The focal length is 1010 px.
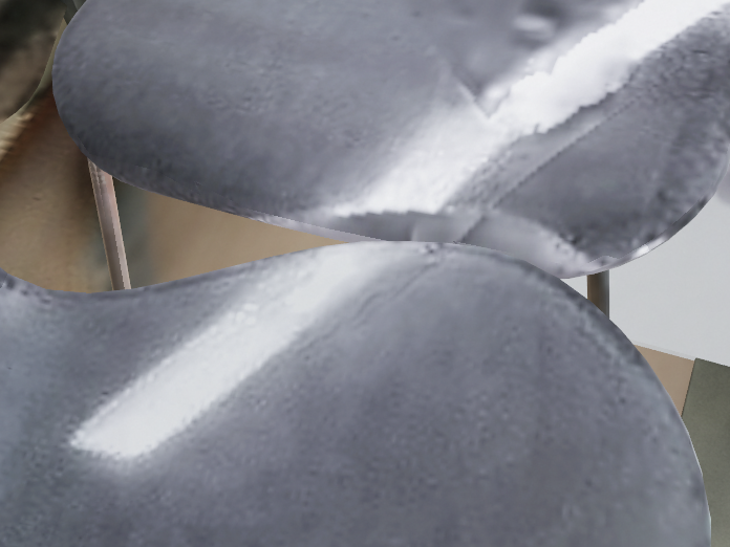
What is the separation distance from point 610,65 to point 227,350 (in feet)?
0.964

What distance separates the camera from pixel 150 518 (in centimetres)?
52.5

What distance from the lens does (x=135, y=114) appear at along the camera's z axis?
25.60 inches

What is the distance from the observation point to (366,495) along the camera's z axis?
19.92 inches

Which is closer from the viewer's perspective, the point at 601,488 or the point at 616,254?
the point at 601,488

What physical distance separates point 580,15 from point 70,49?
0.337 metres

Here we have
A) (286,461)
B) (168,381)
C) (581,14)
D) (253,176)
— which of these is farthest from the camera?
(581,14)

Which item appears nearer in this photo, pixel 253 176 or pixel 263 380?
pixel 263 380

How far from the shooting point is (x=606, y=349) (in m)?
0.514

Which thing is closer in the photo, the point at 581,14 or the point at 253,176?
the point at 253,176

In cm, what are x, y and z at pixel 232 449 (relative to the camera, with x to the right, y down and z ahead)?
(-7.0, 9.3, 53.3)

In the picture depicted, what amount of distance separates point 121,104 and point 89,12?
0.088 metres

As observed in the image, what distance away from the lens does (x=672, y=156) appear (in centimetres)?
57.1

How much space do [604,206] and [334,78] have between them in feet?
0.653

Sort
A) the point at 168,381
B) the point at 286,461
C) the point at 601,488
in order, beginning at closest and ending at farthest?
the point at 601,488
the point at 286,461
the point at 168,381

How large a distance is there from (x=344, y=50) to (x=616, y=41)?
17.5 centimetres

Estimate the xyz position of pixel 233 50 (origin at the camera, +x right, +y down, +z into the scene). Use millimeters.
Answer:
(-86, -146, 673)

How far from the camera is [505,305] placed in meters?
0.527

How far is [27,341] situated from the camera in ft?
1.863

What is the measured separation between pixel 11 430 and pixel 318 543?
0.181m

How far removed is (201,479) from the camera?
0.529 metres

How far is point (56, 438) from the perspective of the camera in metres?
0.550

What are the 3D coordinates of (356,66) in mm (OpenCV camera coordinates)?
(-6, -134, 658)
